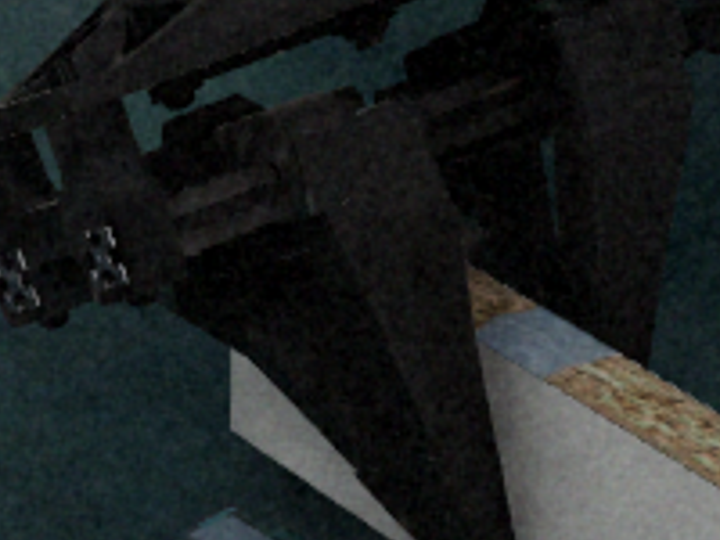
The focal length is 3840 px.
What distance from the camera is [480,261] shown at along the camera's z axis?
0.688m

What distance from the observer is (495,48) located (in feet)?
2.213

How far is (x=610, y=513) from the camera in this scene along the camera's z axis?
645 millimetres

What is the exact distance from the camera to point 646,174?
0.666 meters

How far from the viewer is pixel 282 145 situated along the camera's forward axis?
2.049 feet

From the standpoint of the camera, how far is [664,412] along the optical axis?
64.0 cm

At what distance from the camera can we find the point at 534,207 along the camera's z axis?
699 millimetres
